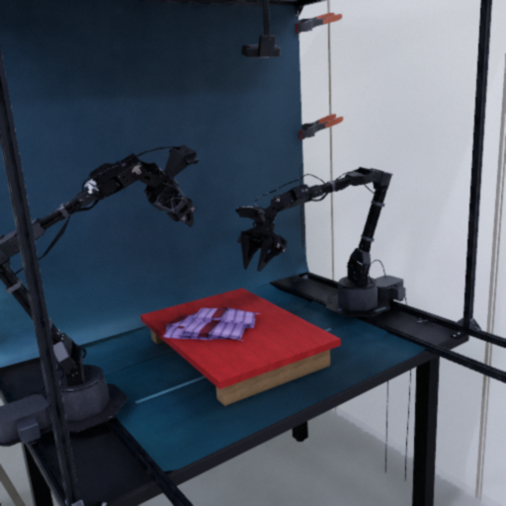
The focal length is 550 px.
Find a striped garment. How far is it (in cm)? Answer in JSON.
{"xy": [215, 319], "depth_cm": 155.5}
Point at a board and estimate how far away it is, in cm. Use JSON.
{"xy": [295, 338], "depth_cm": 148.3}
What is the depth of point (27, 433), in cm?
116.6
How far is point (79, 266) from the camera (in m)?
1.659
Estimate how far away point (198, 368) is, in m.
1.379
